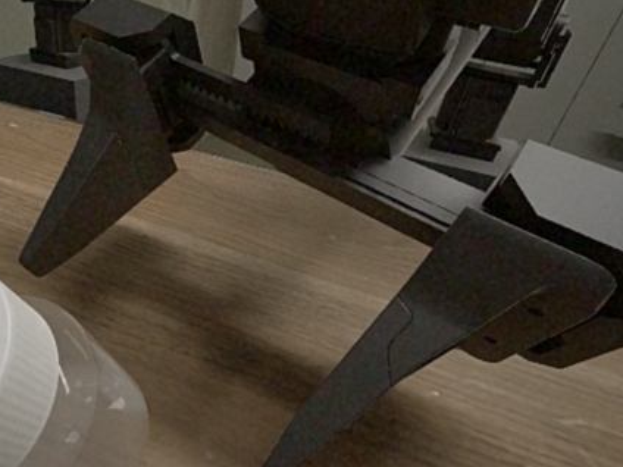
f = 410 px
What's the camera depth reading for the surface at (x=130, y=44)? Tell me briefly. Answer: From the lens, the surface at (x=130, y=44) is about 12.4cm away.
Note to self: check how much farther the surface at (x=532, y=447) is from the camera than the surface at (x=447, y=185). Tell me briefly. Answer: The surface at (x=532, y=447) is farther from the camera than the surface at (x=447, y=185) by 4.4cm.
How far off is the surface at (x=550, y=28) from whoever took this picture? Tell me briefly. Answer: The distance between the lens and the surface at (x=550, y=28) is 36.9cm.
